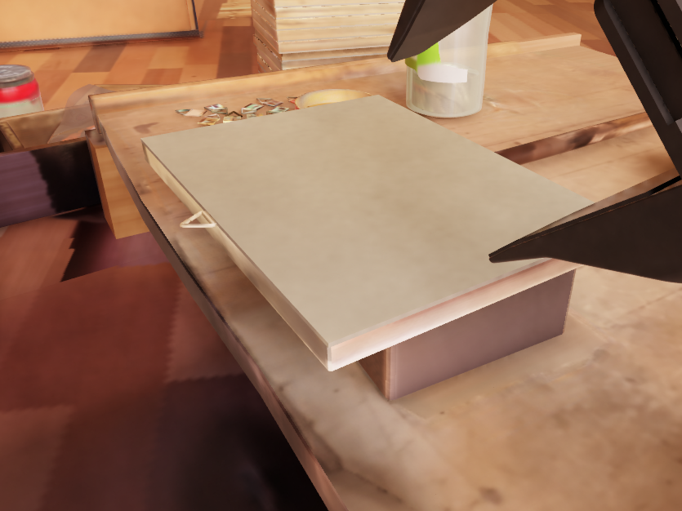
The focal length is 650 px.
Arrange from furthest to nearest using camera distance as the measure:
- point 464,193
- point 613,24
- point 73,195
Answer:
1. point 73,195
2. point 464,193
3. point 613,24

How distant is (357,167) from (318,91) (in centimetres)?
28.9

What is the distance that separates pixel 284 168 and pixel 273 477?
0.18m

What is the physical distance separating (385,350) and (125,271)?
0.37 m

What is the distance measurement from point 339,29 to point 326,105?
0.45 m

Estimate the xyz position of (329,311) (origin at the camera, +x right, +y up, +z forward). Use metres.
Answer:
(-0.004, -0.020, 0.238)

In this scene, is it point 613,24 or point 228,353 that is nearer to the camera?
point 613,24

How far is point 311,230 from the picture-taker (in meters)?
0.29

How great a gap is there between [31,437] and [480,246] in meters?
0.31

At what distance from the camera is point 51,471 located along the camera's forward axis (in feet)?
1.30

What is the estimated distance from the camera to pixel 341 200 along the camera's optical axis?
1.030 feet

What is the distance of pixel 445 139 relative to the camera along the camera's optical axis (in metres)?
0.38

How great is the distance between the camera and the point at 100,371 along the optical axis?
469 mm

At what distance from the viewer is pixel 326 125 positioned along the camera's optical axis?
40.2 cm

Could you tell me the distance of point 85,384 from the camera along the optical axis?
18.05 inches

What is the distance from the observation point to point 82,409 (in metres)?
0.44

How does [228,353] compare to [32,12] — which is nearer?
[228,353]

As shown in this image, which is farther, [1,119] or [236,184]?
[1,119]

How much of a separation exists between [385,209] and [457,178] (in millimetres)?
52

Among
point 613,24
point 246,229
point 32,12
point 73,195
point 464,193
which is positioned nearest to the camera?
point 613,24

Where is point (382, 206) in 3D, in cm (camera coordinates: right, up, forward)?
(2.0, 2.4, 30.8)

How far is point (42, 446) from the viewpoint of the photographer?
414 mm

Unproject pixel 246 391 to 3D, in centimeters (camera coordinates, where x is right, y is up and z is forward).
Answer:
(-6.2, -9.1, 44.6)
